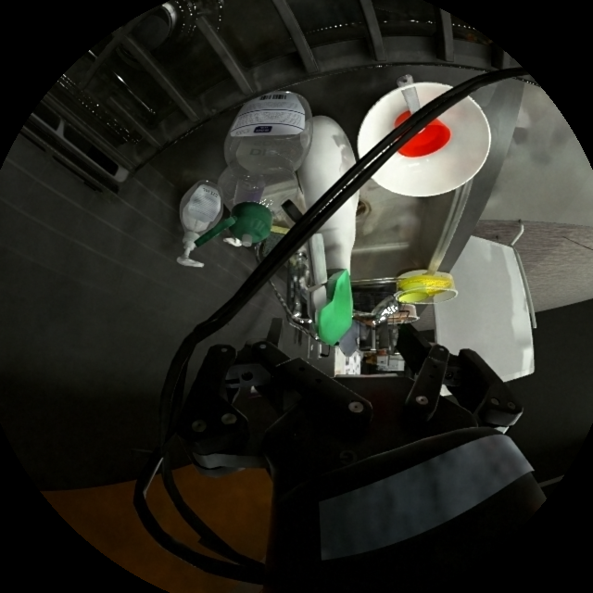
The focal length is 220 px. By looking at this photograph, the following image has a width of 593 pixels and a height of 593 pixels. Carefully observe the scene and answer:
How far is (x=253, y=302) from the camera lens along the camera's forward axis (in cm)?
62.4

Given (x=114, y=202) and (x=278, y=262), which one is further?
(x=114, y=202)

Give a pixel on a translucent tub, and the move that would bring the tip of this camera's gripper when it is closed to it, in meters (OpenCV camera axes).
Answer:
[406,285], offset (0.329, -0.057, 0.508)

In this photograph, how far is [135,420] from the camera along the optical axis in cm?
24.7

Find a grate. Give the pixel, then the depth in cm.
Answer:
(318, 58), 10.6 cm

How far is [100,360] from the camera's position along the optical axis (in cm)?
21.5

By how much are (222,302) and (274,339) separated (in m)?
0.410

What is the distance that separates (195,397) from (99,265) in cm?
30.0

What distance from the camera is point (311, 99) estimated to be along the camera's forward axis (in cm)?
20.6

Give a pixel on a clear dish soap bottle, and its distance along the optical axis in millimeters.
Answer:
(257, 170), 138 millimeters

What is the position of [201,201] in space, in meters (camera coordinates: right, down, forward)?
(-0.163, -0.163, 0.333)

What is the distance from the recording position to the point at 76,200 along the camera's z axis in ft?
0.579

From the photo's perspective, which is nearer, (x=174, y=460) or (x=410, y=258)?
(x=174, y=460)

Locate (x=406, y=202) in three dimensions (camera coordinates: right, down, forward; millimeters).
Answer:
(311, -267, 538)

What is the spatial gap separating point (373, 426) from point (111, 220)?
1.264ft

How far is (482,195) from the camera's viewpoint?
0.303 m

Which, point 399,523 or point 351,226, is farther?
point 351,226

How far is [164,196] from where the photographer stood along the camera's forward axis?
0.336m

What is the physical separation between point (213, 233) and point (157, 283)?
29.2cm

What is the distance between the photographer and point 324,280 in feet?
0.508
